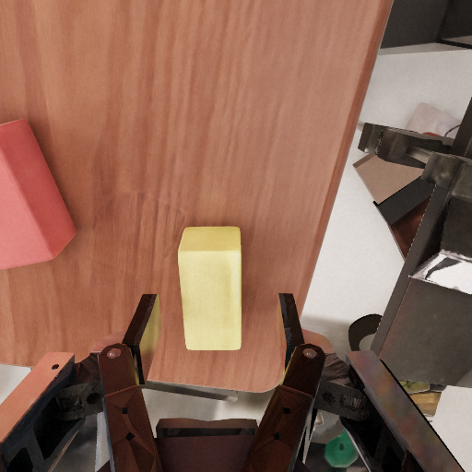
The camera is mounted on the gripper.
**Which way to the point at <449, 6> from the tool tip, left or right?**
Right.

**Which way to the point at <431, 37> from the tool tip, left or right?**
Right.

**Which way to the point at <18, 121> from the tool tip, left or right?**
Left.

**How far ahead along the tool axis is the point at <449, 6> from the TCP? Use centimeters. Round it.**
32 cm.

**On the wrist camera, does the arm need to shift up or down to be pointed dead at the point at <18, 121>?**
Up.

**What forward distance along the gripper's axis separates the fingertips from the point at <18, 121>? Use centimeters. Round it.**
2 cm.

